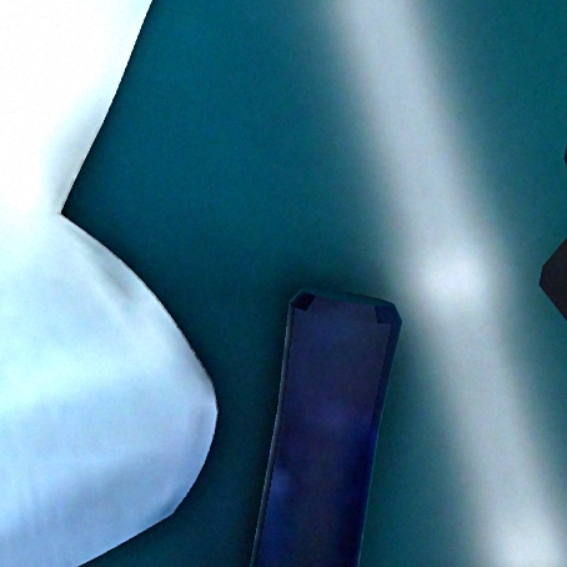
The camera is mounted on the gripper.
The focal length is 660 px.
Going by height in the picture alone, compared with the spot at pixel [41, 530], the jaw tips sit higher.
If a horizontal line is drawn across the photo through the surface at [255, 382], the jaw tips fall above it.
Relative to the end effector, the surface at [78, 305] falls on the left.
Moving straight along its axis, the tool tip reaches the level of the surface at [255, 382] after 2.6 centimetres.
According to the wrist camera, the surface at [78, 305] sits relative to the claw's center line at 4.0 centimetres down.
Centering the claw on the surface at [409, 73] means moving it 2.9 centimetres right and 0.8 centimetres up.
